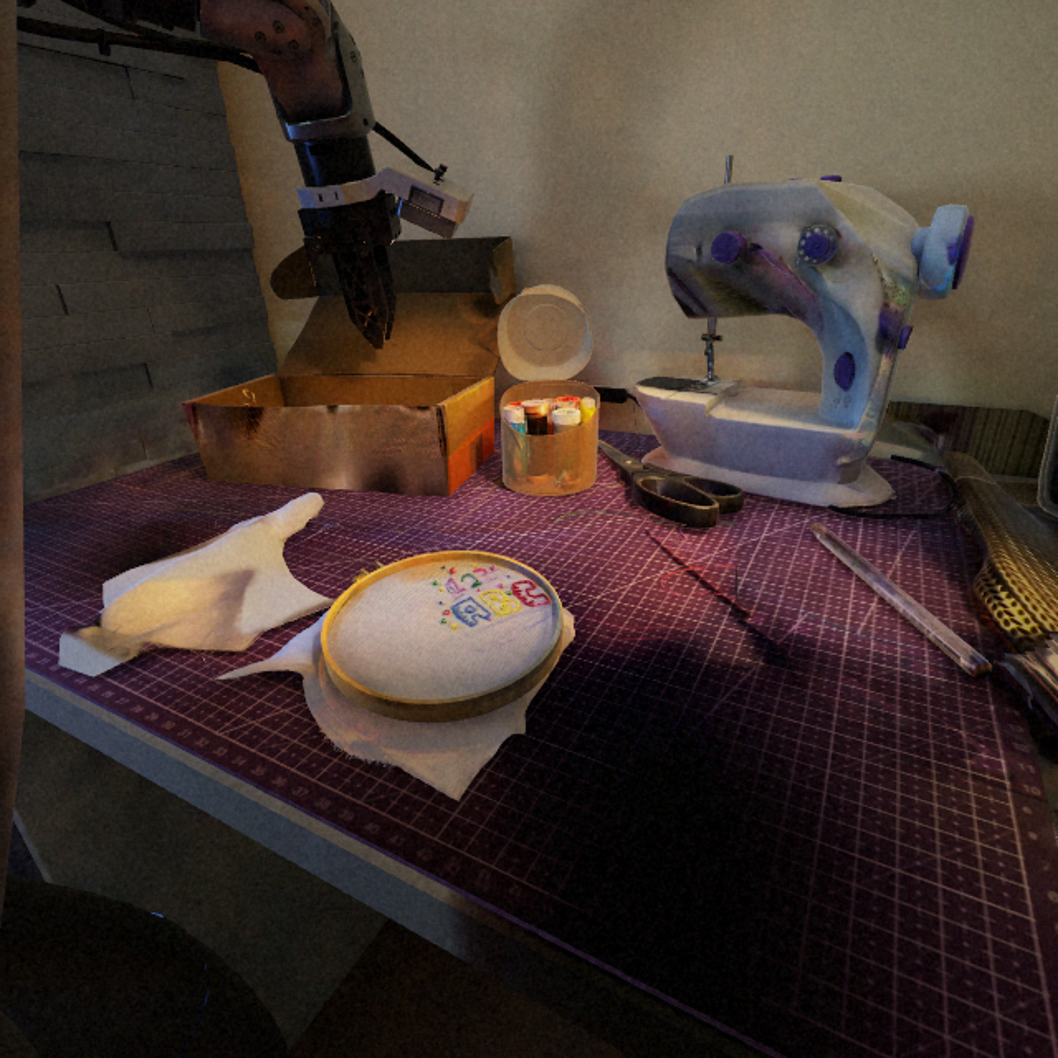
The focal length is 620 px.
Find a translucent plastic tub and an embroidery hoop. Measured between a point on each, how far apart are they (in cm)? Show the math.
Translucent plastic tub: at (544, 329), depth ≈ 48.6 cm
Embroidery hoop: at (414, 681), depth ≈ 23.5 cm
Difference in the image plane ≈ 22.0 cm
Depth difference = 48.6 - 23.5 = 25.1 cm
Straight-line distance = √(difference in the image plane² + depth difference²) = √(22.0² + 25.1²) = 33.4 cm
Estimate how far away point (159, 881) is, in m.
0.569
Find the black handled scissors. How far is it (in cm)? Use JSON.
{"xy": [678, 495], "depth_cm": 41.1}
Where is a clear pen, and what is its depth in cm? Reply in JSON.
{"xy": [933, 630], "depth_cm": 26.3}
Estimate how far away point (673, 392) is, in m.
0.446
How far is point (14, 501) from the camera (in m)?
0.076
